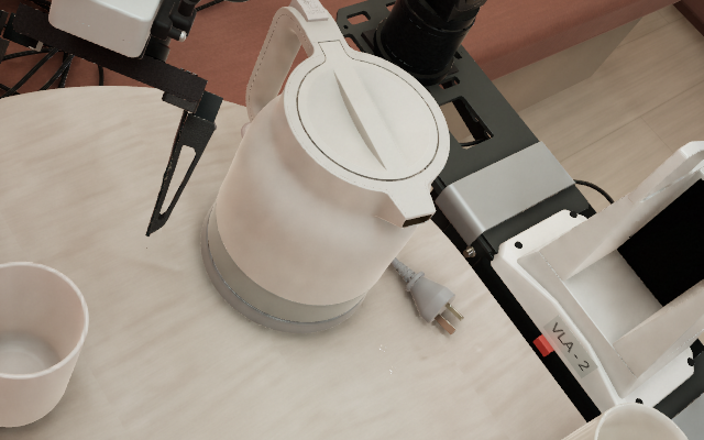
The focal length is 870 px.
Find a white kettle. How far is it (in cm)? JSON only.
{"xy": [285, 224], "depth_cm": 57.6}
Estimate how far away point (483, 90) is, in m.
0.948
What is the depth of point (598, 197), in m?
2.049
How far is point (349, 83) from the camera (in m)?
0.586
